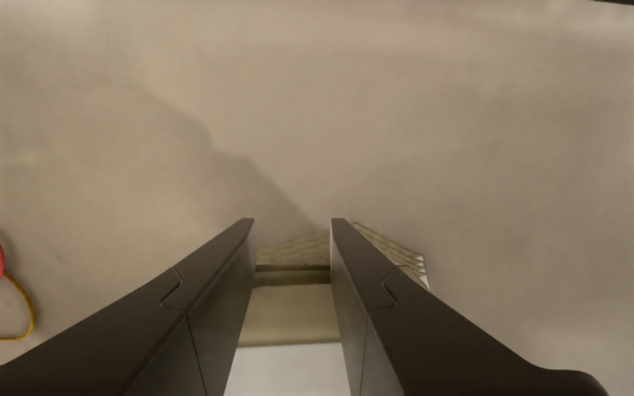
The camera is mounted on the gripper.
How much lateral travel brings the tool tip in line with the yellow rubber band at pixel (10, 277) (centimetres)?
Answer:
left: 11.5 centimetres
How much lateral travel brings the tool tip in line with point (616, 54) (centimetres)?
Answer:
right: 9.8 centimetres
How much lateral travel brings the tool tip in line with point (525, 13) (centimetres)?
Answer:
right: 6.7 centimetres
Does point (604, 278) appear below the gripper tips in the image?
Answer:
yes
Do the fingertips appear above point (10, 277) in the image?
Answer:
yes
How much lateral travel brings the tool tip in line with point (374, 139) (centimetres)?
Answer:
right: 2.6 centimetres
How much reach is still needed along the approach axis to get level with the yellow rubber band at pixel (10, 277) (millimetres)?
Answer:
roughly 27 millimetres
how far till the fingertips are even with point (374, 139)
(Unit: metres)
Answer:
roughly 0.034 metres
